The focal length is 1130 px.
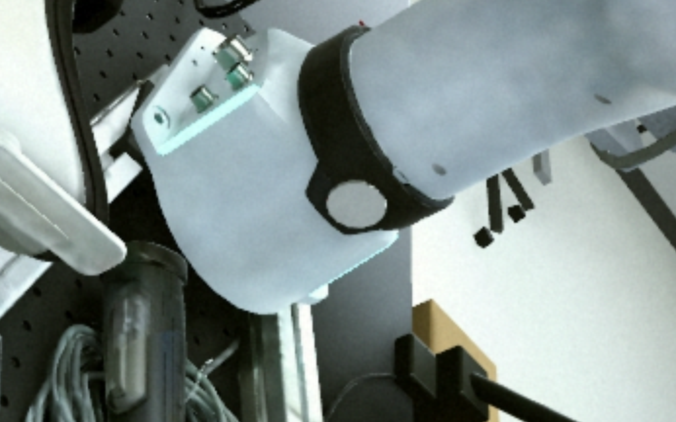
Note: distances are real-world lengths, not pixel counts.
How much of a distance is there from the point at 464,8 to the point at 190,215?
0.204 metres

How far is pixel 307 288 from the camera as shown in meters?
0.731

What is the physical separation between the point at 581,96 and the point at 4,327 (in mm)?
324

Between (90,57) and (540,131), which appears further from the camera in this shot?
(90,57)

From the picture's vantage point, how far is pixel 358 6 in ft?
4.168

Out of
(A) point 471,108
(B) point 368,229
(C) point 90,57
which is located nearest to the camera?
(A) point 471,108

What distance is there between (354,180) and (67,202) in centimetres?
20.2

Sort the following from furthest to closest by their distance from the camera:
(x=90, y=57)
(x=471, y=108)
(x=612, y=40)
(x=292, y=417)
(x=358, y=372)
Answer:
(x=358, y=372) → (x=90, y=57) → (x=292, y=417) → (x=471, y=108) → (x=612, y=40)

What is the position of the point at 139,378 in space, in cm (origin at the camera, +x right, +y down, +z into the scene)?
(-10.5, 8.9, 59.8)

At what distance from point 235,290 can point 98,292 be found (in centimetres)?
8.3

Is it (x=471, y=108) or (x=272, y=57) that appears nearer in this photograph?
(x=471, y=108)

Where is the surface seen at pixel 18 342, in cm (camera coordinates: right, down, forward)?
(-17.1, 7.1, 60.2)

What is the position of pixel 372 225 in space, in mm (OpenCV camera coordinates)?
(20, 9, 668)

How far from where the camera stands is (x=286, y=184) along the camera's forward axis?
65.8 cm

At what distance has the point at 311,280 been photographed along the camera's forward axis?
0.719 meters

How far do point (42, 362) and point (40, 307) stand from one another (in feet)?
0.109

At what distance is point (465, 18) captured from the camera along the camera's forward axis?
1.976ft

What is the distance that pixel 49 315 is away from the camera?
631mm

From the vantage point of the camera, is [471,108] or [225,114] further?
[225,114]

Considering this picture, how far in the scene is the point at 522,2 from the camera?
0.573m

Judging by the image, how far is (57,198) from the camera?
18.99 inches

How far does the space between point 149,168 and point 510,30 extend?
0.244m

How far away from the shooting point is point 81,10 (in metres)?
0.623
